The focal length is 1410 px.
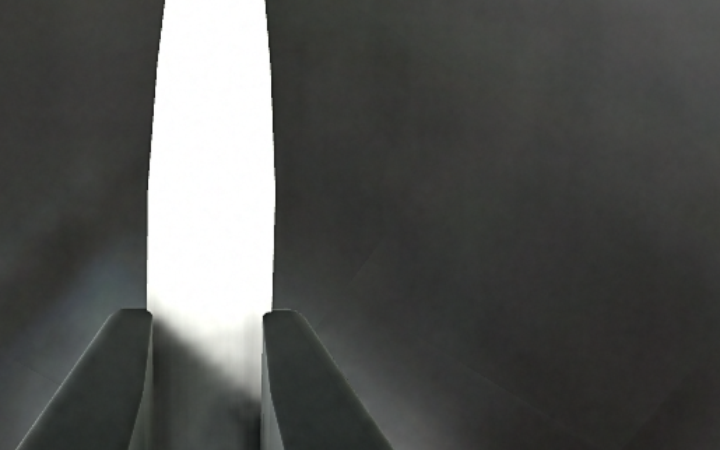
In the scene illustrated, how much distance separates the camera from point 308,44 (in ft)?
0.543

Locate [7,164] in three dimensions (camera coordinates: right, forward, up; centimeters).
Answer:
(-4.3, 16.9, 0.7)

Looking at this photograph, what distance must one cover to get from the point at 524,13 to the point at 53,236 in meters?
0.063

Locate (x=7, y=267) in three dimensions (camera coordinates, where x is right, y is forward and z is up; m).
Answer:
(-0.044, 0.174, -0.005)

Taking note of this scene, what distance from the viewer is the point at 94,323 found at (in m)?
0.178

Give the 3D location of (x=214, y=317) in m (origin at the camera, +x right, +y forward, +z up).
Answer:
(-0.011, 0.110, -0.007)

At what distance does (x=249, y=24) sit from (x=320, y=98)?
0.220 ft

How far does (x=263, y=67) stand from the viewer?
10.3cm

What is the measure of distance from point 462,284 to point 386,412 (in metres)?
0.021

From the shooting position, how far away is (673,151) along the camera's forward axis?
17.4cm

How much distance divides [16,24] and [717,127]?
0.277 feet

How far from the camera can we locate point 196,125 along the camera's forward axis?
0.341 feet

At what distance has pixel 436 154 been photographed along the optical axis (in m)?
0.172

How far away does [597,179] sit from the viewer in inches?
6.88

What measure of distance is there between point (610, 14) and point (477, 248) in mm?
33

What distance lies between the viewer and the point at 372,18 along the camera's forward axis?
16.5 cm

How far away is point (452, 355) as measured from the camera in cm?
18.4
